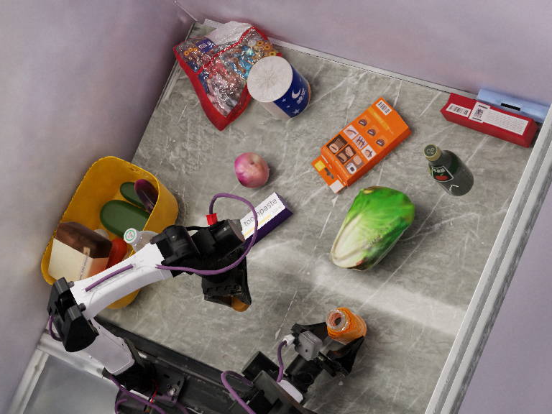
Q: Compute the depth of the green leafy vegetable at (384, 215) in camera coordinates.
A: 2.59 metres
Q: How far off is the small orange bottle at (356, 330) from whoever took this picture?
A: 2.56 metres
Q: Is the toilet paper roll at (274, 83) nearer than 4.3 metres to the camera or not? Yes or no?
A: yes
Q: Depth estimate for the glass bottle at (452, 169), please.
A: 2.53 metres
